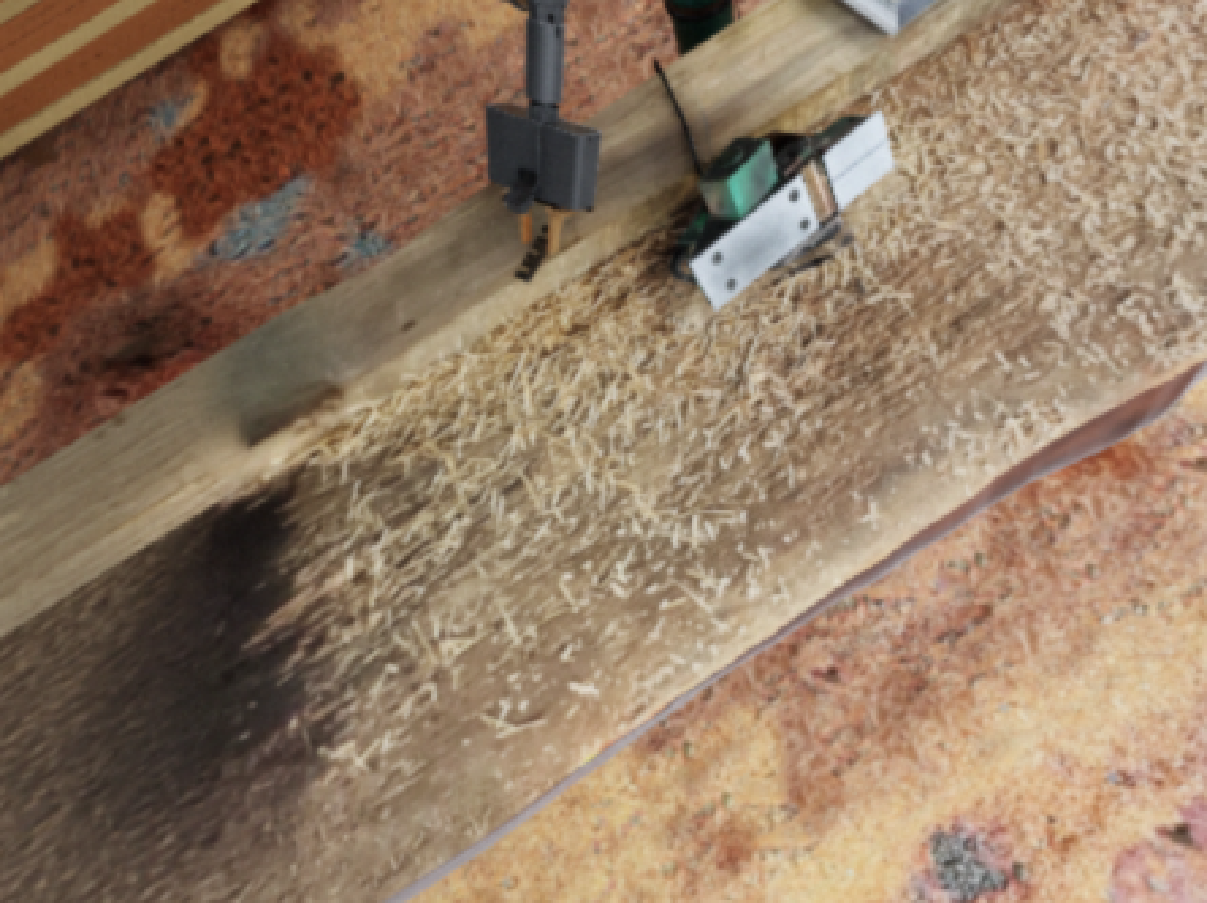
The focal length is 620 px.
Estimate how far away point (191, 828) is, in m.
0.747
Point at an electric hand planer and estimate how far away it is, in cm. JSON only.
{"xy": [777, 226], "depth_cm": 75.2}
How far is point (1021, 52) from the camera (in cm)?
87.4
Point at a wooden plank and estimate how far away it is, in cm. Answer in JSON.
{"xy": [90, 478], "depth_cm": 85.2}
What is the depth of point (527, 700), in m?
0.725
